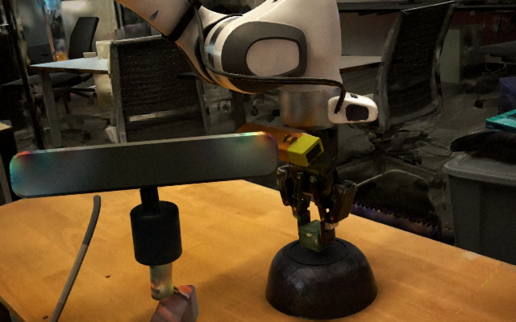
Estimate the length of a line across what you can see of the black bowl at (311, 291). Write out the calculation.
Physical size ≈ 15.9 cm
Edges: (266, 281), (374, 276)
Apparent size = sqrt((374 - 266)^2 + (281 - 276)^2) = 108 px
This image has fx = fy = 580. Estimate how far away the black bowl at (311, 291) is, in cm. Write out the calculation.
Depth = focal length * physical size / apparent size = 580 * 15.9 / 108 = 85.4 cm
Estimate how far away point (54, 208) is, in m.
1.303
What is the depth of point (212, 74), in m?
0.744
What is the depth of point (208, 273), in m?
0.961
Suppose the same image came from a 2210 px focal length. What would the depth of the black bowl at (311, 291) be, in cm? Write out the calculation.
Depth = focal length * physical size / apparent size = 2210 * 15.9 / 108 = 325.4 cm
